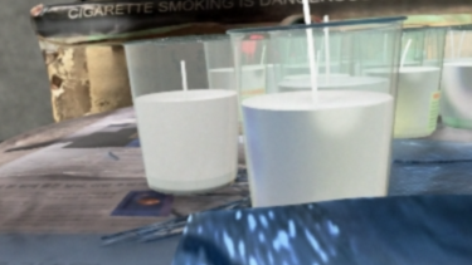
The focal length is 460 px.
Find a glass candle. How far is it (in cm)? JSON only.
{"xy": [196, 94], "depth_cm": 23.5}
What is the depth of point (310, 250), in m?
0.126
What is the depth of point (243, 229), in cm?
13.9
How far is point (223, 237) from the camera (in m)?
0.141
